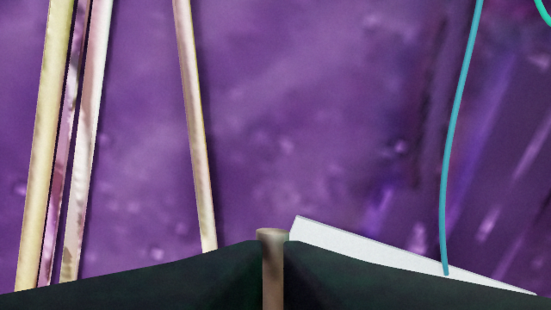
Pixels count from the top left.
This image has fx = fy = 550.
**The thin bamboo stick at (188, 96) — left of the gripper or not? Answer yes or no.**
Yes

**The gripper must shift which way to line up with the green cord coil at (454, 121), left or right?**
Right

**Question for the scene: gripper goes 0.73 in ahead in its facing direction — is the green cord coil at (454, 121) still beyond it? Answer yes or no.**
Yes

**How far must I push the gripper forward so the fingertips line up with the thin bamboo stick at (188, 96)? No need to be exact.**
5 cm

